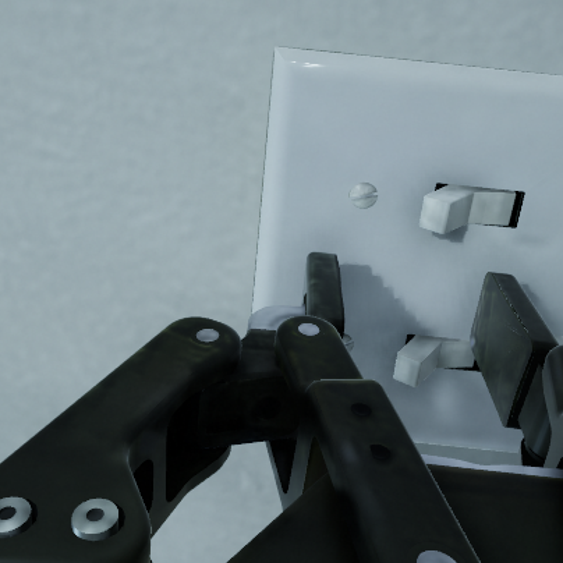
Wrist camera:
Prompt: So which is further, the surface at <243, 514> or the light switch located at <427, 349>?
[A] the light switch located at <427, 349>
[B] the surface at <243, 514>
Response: B

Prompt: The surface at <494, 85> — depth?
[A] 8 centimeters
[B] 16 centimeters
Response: B

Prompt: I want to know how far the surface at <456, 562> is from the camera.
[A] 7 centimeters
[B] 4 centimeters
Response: A

